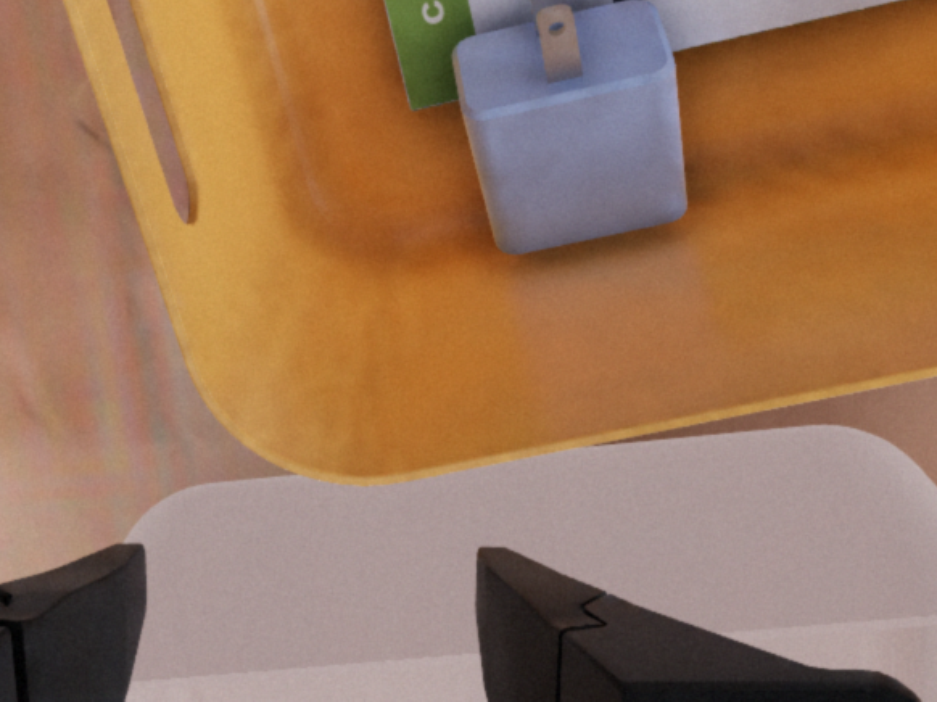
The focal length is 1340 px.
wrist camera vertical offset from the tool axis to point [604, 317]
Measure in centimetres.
1.6 cm up
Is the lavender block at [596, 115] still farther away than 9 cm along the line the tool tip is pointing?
no
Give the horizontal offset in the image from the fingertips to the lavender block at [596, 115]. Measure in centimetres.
4.8 cm right
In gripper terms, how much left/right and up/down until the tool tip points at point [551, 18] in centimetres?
3.8 cm right, then 7.0 cm up
